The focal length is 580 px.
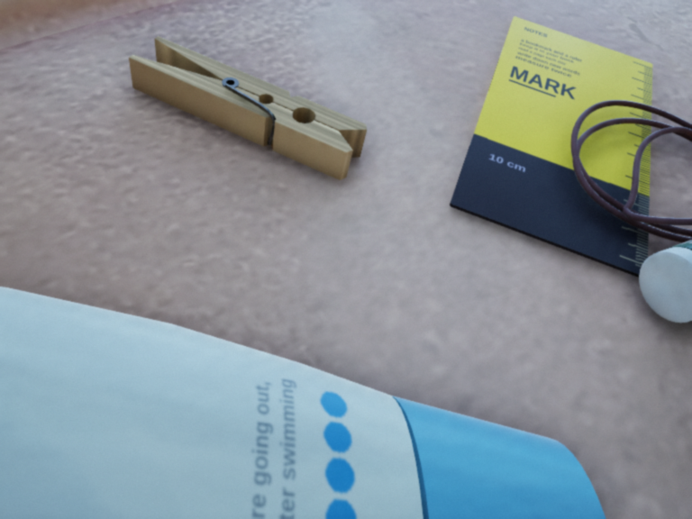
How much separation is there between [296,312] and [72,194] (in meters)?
0.056

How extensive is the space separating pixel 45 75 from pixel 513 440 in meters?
0.140

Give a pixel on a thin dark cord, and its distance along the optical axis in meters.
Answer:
(586, 181), 0.148 meters

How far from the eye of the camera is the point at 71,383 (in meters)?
0.063

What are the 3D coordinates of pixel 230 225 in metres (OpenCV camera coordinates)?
(-0.026, -0.007, 0.129)

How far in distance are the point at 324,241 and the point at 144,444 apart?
0.245 feet

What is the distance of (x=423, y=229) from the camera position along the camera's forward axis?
13.7cm

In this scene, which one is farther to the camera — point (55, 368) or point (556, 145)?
point (556, 145)

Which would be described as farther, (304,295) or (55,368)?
(304,295)

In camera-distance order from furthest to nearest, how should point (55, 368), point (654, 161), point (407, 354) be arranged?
1. point (654, 161)
2. point (407, 354)
3. point (55, 368)

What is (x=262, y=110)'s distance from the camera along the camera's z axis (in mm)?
138

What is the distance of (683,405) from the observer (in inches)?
4.72

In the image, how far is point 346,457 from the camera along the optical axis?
70 millimetres

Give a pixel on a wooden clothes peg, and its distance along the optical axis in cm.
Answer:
(241, 98), 14.0 cm

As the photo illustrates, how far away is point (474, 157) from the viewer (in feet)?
0.503

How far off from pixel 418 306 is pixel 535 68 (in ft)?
0.338

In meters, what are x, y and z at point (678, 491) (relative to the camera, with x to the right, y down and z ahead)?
(0.062, 0.043, 0.109)

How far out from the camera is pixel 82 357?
66 millimetres

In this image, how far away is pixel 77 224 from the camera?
0.401ft
